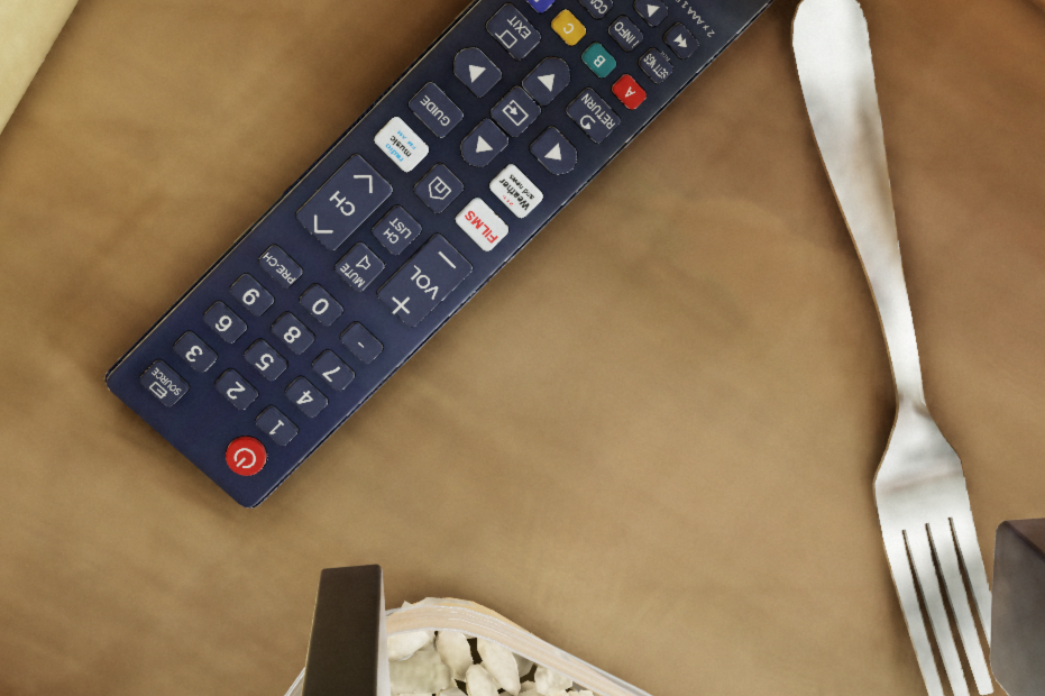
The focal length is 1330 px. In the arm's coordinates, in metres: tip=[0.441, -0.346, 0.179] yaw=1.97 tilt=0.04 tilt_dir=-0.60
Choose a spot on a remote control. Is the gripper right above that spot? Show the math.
Remote control: pixel (612, 63)
Spot straight below the gripper: (580, 302)
Error right in the image ~ 0.006 m
Error up in the image ~ 0.056 m
Image right, in the arm's axes = (cos(yaw), sin(yaw)) = (cos(1.97), sin(1.97)) = (-0.389, 0.921)
Image up, in the arm's axes = (-sin(yaw), cos(yaw)) = (-0.921, -0.389)
Move = error right * image right + error up * image up = 0.006 * (-0.389, 0.921) + 0.056 * (-0.921, -0.389) = (-0.054, -0.016) m
New position = tip + move = (0.441, -0.346) + (-0.054, -0.016) = (0.387, -0.362) m
Distance to move = sqrt((-0.054)**2 + (-0.016)**2) = 0.056 m
Lined up (within 0.02 m)? 0.056 >= 0.02, so no
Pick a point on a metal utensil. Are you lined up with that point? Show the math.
Metal utensil: pixel (929, 483)
Spot straight below the gripper: (580, 302)
Error right in the image ~ 0.083 m
Error up in the image ~ -0.049 m
Image right, in the arm's axes = (cos(yaw), sin(yaw)) = (cos(1.97), sin(1.97)) = (-0.389, 0.921)
Image up, in the arm's axes = (-sin(yaw), cos(yaw)) = (-0.921, -0.389)
Move = error right * image right + error up * image up = 0.083 * (-0.389, 0.921) + (-0.049) * (-0.921, -0.389) = (0.013, 0.096) m
New position = tip + move = (0.441, -0.346) + (0.013, 0.096) = (0.454, -0.250) m
Distance to move = sqrt(0.013**2 + 0.096**2) = 0.097 m
Lined up (within 0.02 m)? 0.097 >= 0.02, so no
